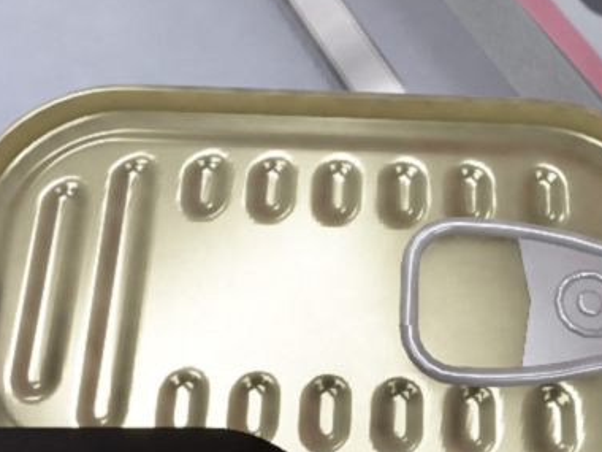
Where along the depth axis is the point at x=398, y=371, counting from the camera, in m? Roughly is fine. 0.10 m.
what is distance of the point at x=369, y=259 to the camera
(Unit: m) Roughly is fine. 0.11 m.
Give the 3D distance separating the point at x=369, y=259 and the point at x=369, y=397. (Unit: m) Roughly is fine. 0.02 m.
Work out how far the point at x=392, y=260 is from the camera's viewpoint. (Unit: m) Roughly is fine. 0.11 m.
